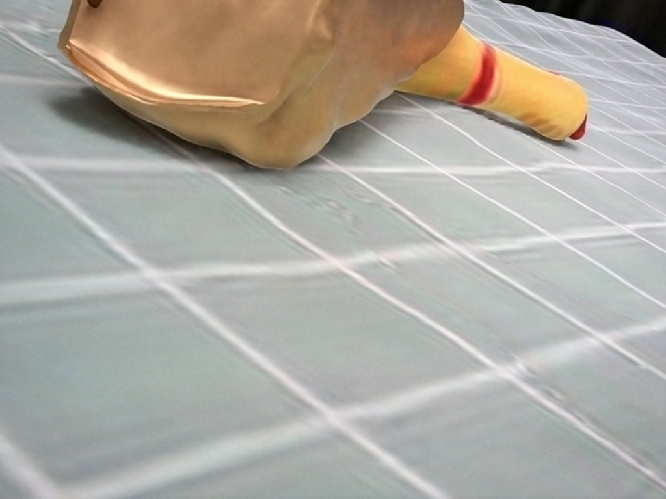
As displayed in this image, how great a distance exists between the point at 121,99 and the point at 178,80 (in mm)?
15

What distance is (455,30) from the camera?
0.35 metres

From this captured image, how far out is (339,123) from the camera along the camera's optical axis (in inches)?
10.21

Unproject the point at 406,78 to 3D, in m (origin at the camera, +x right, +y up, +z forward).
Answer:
(0.021, 0.050, 0.315)

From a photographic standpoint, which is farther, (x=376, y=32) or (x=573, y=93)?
(x=573, y=93)

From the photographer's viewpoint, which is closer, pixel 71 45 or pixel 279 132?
pixel 71 45

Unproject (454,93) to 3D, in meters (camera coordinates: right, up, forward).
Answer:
(0.042, 0.054, 0.373)

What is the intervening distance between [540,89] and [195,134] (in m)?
0.19

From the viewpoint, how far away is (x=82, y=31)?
213mm

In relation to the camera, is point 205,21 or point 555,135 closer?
point 205,21

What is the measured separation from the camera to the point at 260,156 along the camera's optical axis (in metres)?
0.23

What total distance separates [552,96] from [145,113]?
0.20 meters

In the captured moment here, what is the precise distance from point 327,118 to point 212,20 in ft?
0.12

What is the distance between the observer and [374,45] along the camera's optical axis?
0.26 metres

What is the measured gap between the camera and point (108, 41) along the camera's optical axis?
0.21m

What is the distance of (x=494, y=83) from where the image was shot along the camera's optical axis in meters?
0.37

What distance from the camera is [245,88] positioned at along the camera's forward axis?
0.724 ft
